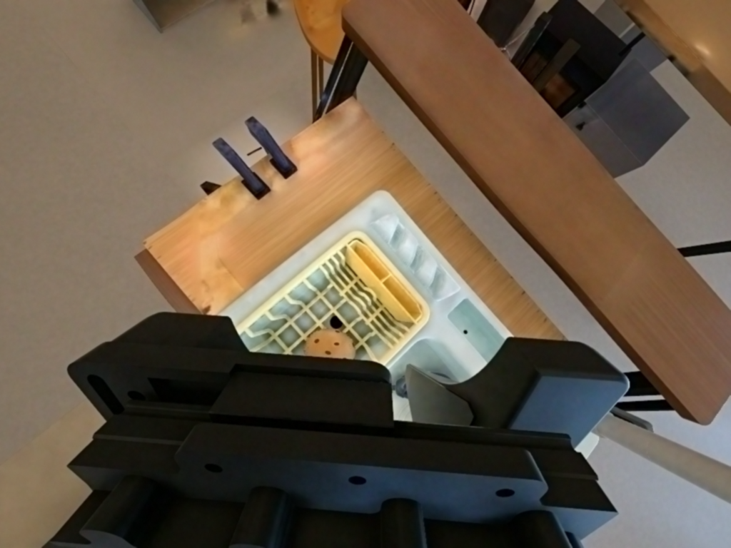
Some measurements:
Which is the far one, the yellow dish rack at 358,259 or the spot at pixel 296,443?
The yellow dish rack at 358,259.
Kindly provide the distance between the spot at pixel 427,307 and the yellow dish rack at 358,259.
About 9.2 cm.
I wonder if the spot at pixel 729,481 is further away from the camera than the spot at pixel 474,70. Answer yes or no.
No.
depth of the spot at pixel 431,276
About 23.4 cm.
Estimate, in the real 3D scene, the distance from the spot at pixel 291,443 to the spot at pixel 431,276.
About 22.0 cm.
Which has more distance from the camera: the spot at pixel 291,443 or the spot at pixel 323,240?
The spot at pixel 323,240.
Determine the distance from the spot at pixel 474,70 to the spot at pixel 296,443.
About 39.7 cm.
